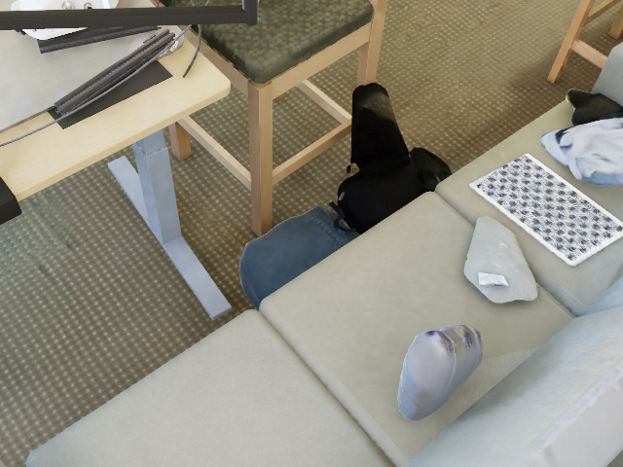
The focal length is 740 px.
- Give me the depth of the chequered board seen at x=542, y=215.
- I'd say 1.89 metres.
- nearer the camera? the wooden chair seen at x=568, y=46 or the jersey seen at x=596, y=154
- The nearer one is the jersey.
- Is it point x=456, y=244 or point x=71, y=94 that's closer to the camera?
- Point x=71, y=94 is nearer.
